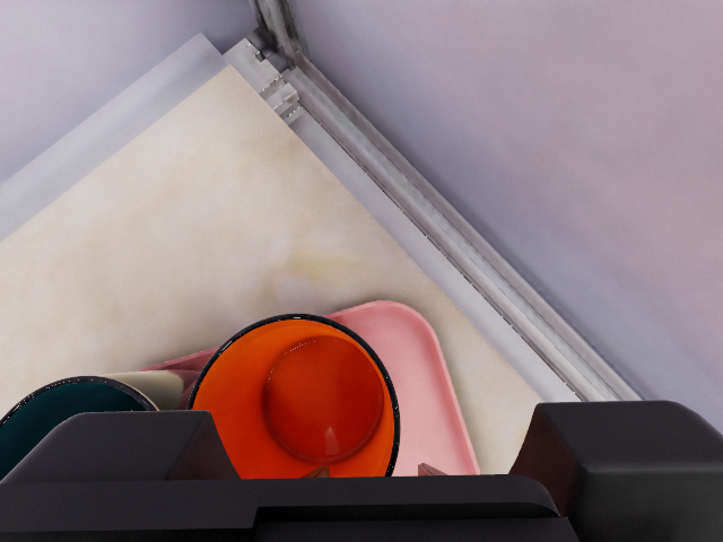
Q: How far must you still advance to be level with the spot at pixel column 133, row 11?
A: 19.5 centimeters
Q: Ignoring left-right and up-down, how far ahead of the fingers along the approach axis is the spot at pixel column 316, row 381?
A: 8.3 centimeters
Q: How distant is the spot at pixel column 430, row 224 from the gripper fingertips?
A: 20.2 centimeters
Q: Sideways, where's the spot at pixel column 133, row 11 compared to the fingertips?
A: left by 15.9 centimeters
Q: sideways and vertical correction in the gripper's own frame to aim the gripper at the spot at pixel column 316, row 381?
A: left by 3.3 centimeters, down by 2.1 centimeters
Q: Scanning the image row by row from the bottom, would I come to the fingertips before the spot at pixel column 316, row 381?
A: yes
